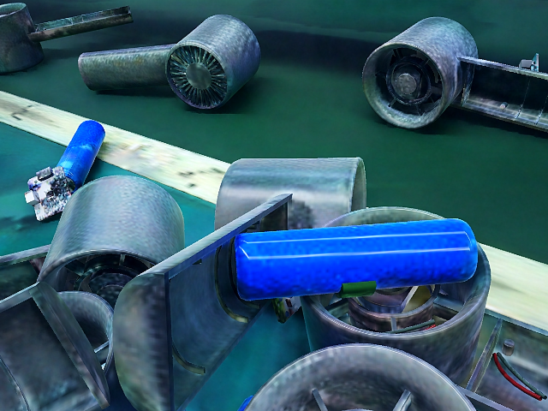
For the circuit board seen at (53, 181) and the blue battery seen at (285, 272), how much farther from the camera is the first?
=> Close to 160 mm.
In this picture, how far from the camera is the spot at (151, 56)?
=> 386 mm, roughly.
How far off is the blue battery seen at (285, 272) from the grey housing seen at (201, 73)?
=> Approximately 257 mm.
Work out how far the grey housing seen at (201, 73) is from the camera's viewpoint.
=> Estimated at 357 mm.
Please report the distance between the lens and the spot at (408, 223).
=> Maybe 139 mm.
